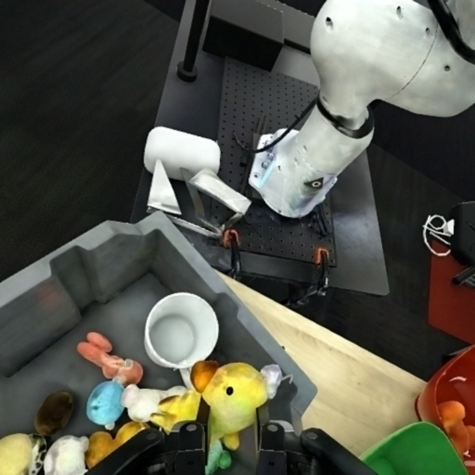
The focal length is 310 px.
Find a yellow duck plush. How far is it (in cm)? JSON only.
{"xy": [237, 400], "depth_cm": 17.2}
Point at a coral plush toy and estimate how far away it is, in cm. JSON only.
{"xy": [93, 350], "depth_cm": 34.7}
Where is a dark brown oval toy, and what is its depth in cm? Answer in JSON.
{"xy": [48, 414], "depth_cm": 31.4}
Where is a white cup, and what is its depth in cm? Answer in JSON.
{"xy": [193, 339], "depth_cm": 41.6}
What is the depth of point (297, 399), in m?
0.326
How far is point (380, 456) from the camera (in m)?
0.448
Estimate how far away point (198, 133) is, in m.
0.747
